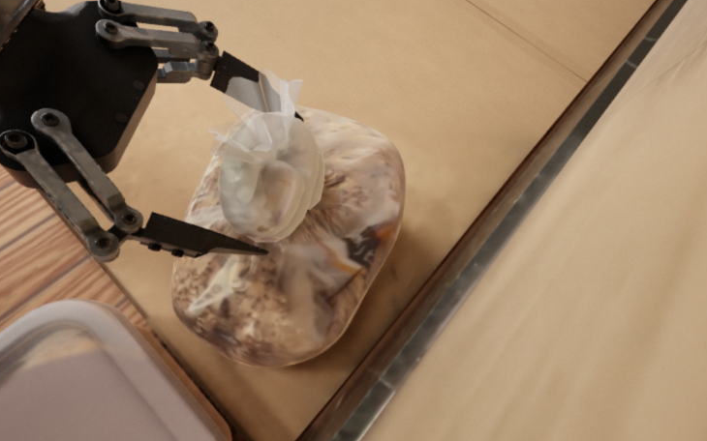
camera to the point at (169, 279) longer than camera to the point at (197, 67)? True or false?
true
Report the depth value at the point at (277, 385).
Around 28.2 cm.
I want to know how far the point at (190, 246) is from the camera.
The depth is 14.3 cm.
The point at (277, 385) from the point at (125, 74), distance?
26.2 cm or so.
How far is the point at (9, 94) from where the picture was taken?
Estimated at 11.6 cm.
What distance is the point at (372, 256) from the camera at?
Estimated at 24.5 cm.
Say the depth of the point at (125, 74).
That's 14.1 cm.
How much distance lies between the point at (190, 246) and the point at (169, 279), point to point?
That's roughly 19.7 cm.
